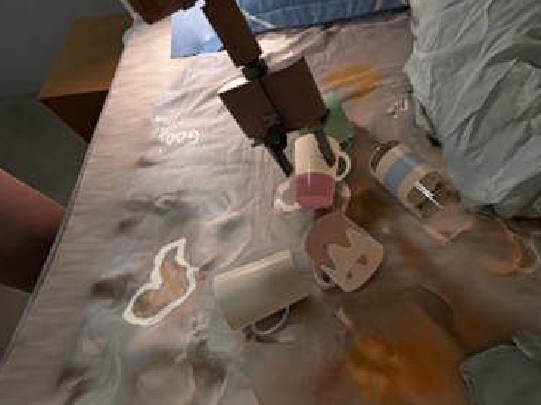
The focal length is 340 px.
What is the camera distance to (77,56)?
1.118 m

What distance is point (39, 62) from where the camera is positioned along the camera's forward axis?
1.708m

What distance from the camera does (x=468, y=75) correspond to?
50.6 cm

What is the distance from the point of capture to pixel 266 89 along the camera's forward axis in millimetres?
491

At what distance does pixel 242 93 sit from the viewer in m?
0.513

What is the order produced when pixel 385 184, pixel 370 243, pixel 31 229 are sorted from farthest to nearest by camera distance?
pixel 31 229
pixel 385 184
pixel 370 243

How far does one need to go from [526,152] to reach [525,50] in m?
0.149

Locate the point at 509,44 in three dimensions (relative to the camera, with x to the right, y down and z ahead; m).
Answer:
(0.368, -0.237, 0.443)

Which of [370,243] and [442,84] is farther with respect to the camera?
[442,84]

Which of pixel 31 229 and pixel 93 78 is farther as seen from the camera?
pixel 93 78

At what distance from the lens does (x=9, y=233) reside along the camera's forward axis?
2.293 ft

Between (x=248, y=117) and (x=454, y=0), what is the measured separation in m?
0.418

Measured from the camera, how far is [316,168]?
0.557 m

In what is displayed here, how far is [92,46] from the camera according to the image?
44.45 inches

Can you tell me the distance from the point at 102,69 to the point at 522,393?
1.154 meters

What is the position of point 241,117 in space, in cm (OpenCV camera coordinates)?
(-2.2, -12.8, 54.4)

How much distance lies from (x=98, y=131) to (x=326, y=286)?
2.030ft
